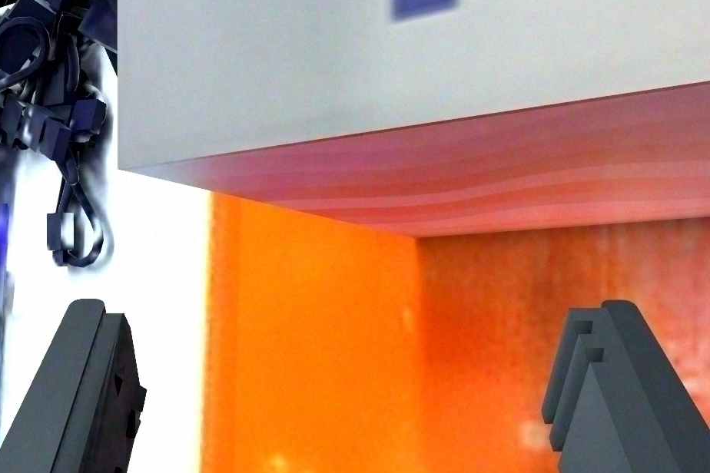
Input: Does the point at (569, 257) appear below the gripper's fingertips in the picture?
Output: No
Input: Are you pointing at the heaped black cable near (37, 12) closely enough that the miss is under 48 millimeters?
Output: No
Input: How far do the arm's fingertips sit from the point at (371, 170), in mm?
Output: 48 millimeters
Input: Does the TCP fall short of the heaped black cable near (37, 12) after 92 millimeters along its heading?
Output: Yes
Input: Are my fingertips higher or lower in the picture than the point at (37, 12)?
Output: Lower
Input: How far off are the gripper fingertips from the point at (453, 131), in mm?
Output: 35 millimeters
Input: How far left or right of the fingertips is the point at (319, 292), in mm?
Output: Left: 3 millimeters
